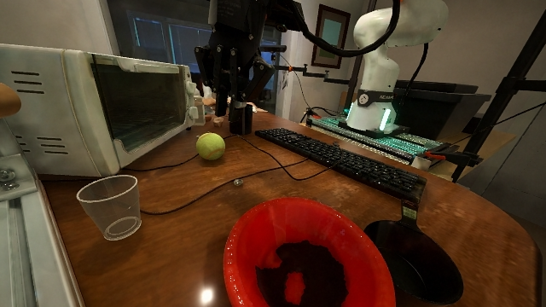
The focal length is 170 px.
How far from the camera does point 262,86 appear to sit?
258mm

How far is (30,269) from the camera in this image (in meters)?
0.15

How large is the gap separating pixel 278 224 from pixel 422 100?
0.85m

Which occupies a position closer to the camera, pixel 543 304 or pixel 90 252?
pixel 90 252

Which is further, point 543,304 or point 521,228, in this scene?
point 543,304

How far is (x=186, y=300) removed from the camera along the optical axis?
0.522 ft

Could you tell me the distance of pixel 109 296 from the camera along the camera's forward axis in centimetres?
15.7

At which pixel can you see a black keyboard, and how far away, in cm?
(353, 170), 38.1 cm

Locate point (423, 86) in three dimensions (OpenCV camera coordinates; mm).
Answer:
(626, -279, 720)

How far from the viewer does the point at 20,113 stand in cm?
23.6

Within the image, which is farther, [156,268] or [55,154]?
[55,154]

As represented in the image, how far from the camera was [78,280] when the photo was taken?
167mm

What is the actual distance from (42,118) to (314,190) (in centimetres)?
42.6

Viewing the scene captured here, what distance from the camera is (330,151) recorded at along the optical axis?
0.47 metres

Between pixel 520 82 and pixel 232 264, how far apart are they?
2.776 ft

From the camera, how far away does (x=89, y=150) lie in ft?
0.85

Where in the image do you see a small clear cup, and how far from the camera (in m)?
[110,206], 0.183 m

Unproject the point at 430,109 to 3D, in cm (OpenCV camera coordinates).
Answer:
(64.1, -17.9, 70.4)

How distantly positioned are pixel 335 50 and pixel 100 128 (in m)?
0.37
